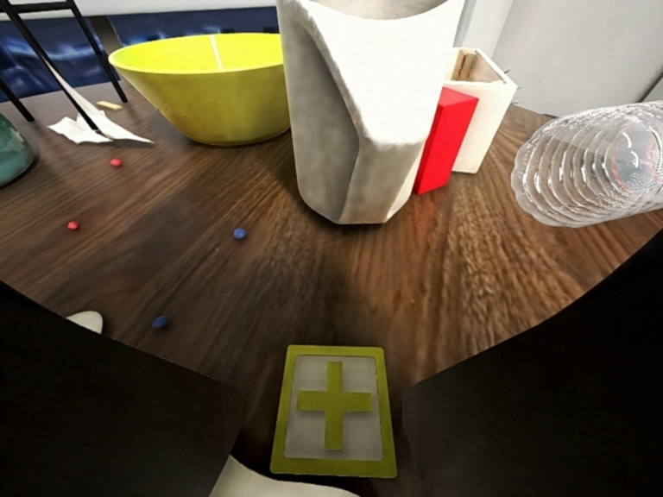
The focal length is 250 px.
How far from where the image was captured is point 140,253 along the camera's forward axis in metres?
0.14

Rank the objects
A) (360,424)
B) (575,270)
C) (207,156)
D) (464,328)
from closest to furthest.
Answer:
(360,424), (464,328), (575,270), (207,156)

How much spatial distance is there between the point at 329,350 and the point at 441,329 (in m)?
0.06

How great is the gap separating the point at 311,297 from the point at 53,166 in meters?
0.26

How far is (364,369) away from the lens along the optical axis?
7.2 cm

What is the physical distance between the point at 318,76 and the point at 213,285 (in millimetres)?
108

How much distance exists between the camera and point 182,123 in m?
0.21

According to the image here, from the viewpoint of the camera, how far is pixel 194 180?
19.5 centimetres

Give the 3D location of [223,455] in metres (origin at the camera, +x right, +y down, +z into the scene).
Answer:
(-0.029, 0.055, 0.065)

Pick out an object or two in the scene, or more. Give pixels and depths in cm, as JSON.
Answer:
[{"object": "black stand", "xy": [37, 48], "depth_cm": 21.0}, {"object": "white napkin", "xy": [79, 135], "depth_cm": 24.0}, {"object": "yellow bowl", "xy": [243, 97], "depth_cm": 18.7}, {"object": "plastic water bottle", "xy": [621, 173], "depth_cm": 11.3}, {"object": "cube", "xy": [321, 424], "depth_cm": 6.3}]

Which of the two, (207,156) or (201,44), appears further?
(201,44)

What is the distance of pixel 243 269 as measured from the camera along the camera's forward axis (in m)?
0.13

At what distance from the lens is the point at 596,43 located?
35.10 inches

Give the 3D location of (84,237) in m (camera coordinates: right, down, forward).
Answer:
(-0.153, -0.007, 0.152)

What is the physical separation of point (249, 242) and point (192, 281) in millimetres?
37

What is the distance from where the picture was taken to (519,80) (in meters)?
1.12

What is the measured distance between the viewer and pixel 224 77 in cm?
16.9

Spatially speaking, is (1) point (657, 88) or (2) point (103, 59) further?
(1) point (657, 88)
